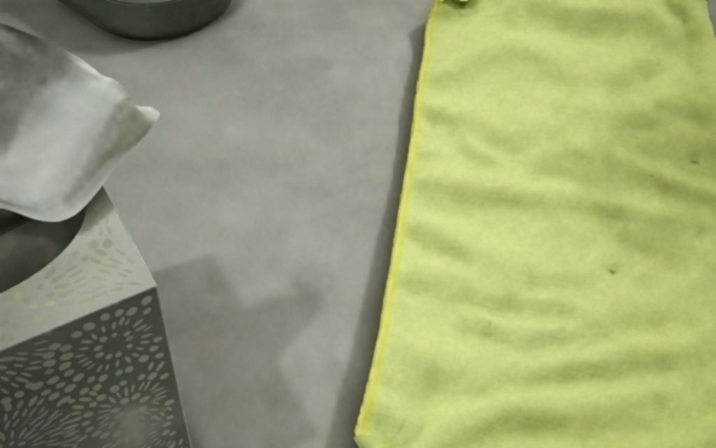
1. Need depth of the spot at pixel (630, 258) from the camera.
[1] 0.102m [2] 0.217m [3] 0.464m
3
2. Please verify whether the lens is less than 0.2m from the spot at pixel (652, 170).
[1] No [2] Yes
1
3. the spot at pixel (180, 66) or the spot at pixel (24, 445) nearer to camera
[1] the spot at pixel (180, 66) [2] the spot at pixel (24, 445)
2
4. Estimate the distance that separates the spot at pixel (593, 231) and the spot at pixel (630, 258).
[1] 0.012m [2] 0.102m [3] 0.024m [4] 0.050m
3
